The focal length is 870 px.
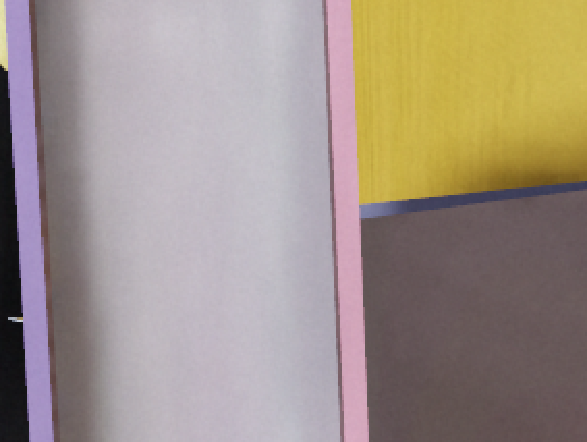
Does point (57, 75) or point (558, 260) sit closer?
point (57, 75)

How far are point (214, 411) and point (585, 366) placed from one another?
17.3 centimetres

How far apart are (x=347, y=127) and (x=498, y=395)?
0.637 feet

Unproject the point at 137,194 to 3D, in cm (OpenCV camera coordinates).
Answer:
(-1.4, -0.2, 7.6)

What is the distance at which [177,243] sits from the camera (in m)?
0.08

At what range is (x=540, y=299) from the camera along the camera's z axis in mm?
240

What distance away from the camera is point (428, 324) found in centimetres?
27.9

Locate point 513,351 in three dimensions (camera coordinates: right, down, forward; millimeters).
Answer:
(61, 37, 248)

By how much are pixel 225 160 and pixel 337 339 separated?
18 mm

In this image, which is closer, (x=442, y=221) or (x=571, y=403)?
(x=571, y=403)

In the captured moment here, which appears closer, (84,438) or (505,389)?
(84,438)

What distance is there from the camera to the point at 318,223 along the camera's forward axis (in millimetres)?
77

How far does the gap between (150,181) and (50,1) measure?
18mm

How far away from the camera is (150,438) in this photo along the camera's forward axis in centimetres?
7.4

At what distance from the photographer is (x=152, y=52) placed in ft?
0.25

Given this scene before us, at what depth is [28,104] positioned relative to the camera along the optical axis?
0.07 metres

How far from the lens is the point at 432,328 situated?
0.28 metres

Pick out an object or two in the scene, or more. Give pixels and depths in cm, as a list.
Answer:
- book [245,187]: 7.7 cm
